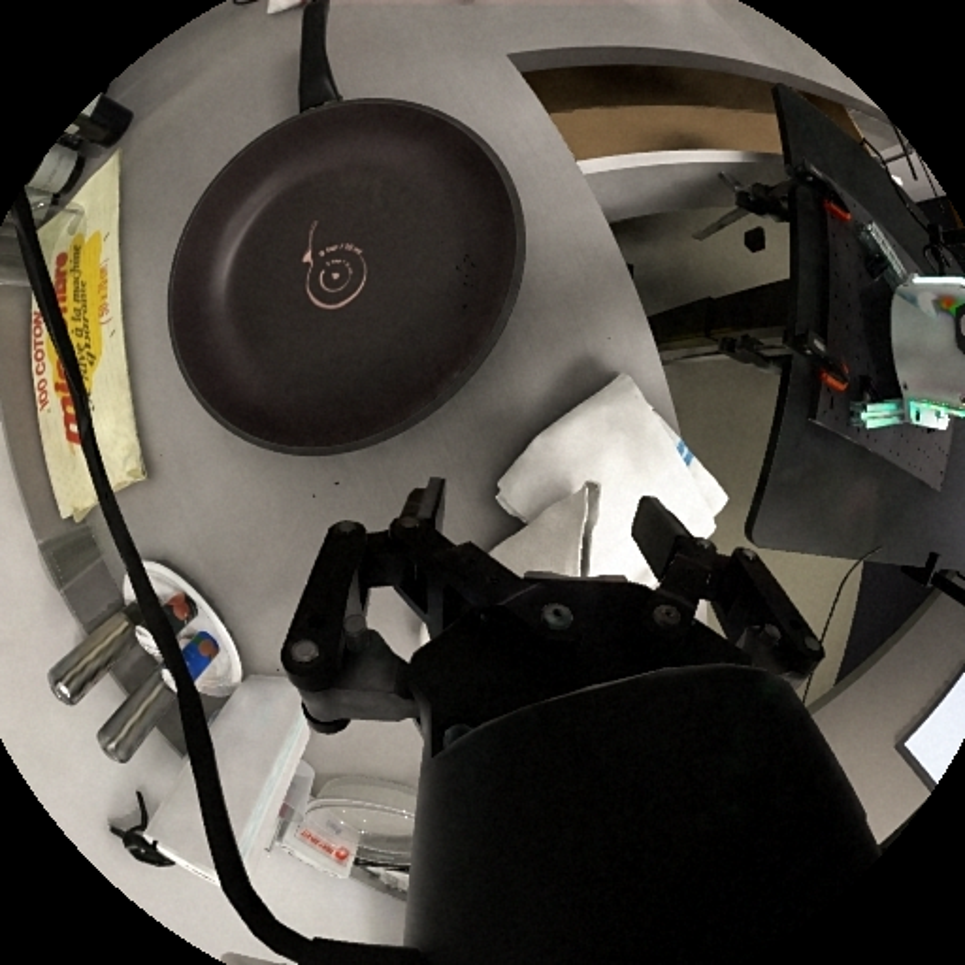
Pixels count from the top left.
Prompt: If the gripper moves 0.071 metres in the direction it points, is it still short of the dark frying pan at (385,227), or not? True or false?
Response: True.

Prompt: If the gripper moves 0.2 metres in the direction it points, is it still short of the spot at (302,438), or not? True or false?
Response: False.

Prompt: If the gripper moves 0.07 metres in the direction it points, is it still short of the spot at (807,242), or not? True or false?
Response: True.

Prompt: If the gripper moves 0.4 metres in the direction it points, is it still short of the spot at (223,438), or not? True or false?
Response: False.

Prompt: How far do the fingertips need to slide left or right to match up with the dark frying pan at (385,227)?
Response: Left: 0.112 metres.

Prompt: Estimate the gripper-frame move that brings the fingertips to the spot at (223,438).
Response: Left: 0.291 metres; down: 0.013 metres; forward: 0.152 metres.

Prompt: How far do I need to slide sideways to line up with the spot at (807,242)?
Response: Right: 0.310 metres.

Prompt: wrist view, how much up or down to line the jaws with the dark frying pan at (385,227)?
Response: Up: 0.169 metres.

